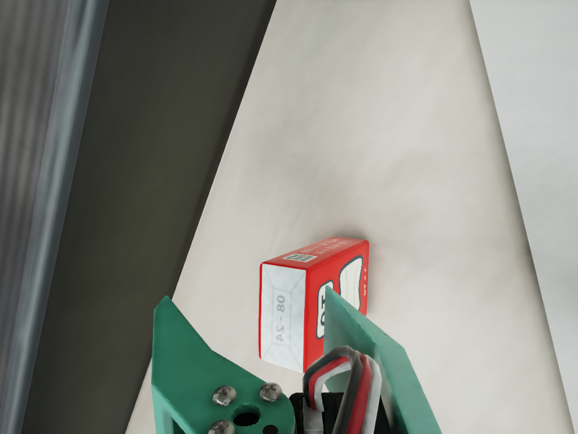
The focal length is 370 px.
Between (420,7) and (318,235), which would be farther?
(318,235)

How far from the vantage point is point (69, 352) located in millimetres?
263

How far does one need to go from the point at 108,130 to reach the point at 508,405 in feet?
0.847

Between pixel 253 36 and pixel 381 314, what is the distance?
7.73 inches

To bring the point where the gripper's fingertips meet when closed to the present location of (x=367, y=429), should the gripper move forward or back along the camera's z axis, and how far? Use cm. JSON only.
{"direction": "back", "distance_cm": 10.5}

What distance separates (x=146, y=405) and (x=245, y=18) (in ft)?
1.161

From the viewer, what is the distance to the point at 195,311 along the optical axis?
31.5 cm

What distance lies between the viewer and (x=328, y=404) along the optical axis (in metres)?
0.084

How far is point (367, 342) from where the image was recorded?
0.104m

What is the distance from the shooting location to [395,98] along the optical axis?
0.694ft

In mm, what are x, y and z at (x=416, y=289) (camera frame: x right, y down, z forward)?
(74, 42, 217)

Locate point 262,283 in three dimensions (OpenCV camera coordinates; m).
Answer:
(-0.013, 0.032, 0.179)

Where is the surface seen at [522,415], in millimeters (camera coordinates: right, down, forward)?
(123, 104, 196)

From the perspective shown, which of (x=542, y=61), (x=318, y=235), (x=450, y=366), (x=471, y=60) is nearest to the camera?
(x=542, y=61)

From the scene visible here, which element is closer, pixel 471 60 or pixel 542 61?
pixel 542 61

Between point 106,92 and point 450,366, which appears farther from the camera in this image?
point 450,366

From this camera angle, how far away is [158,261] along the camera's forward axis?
28.9 cm

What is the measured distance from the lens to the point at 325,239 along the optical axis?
0.231 meters

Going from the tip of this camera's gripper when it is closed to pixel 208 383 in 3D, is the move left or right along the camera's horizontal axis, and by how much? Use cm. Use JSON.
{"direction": "left", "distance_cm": 1.8}

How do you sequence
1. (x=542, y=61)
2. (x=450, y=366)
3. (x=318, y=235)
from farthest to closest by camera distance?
(x=318, y=235) → (x=450, y=366) → (x=542, y=61)

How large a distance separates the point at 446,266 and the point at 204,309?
0.194 m

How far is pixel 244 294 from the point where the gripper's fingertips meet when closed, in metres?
0.146

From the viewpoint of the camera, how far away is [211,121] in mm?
256

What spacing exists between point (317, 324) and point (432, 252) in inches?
3.20

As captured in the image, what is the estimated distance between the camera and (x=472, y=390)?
0.681ft

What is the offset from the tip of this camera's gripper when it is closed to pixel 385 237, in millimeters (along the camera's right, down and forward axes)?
(58, -32, 80)

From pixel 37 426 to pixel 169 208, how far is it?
0.190 m
